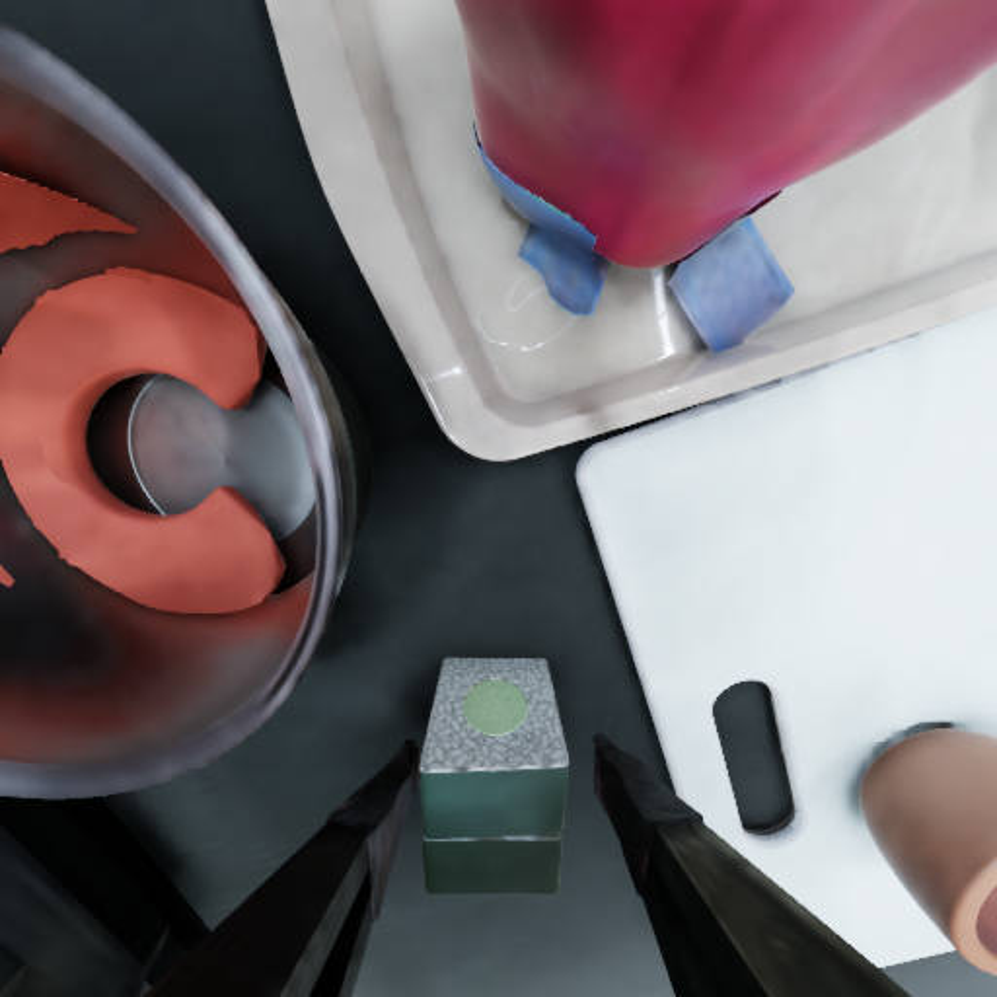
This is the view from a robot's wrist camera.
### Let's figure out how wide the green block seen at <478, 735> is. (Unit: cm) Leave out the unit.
3.7

